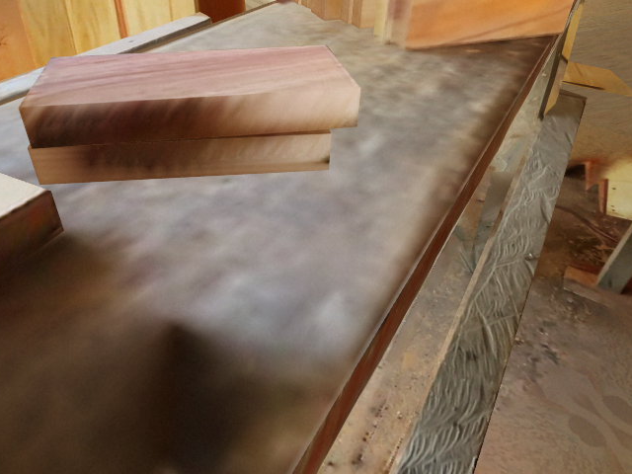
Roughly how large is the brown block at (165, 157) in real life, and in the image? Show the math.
Actual size ≈ 15.9 cm
Edges: (32, 164), (330, 149)
Apparent size = √((330 − 32)² + (164 − 149)²) = 298 px
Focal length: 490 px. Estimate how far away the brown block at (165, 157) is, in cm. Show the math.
Distance = focal length × actual size / apparent size = 490 × 15.9 / 298 = 26.1 cm
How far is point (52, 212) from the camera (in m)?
0.223
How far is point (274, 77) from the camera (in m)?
0.271
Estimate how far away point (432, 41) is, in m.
0.459
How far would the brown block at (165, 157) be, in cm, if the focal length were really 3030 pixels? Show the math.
Distance = focal length × actual size / apparent size = 3030 × 15.9 / 298 = 161.7 cm
